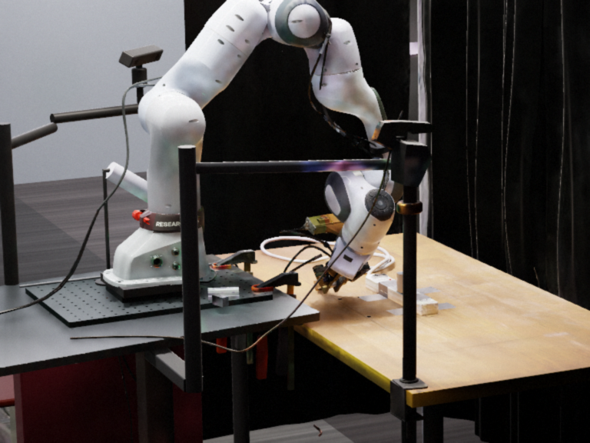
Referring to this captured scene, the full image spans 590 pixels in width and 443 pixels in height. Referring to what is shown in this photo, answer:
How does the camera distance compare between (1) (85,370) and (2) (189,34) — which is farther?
(2) (189,34)

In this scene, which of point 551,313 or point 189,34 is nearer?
point 551,313

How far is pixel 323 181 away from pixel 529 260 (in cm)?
65.6

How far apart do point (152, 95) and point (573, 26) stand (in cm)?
93.0

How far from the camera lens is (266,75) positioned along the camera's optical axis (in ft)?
14.282

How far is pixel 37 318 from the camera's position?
3538 millimetres

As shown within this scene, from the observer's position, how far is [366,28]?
441.6cm

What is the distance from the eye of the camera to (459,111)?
442.4cm

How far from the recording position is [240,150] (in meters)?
4.358

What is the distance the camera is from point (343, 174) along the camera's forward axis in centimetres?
371.2

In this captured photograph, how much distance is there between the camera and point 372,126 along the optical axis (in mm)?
3739

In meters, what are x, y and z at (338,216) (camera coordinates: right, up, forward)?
(0.093, 0.011, 3.714)

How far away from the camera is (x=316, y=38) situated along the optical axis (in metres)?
3.571

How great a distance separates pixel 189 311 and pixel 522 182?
1.160 m

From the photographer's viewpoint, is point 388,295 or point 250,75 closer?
point 388,295

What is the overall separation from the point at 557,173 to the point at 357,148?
2.371 ft

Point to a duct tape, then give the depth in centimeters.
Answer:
[382, 287], 392.6 centimeters

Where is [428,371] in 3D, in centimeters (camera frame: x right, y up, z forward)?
(25.9, -29.0, 338.6)
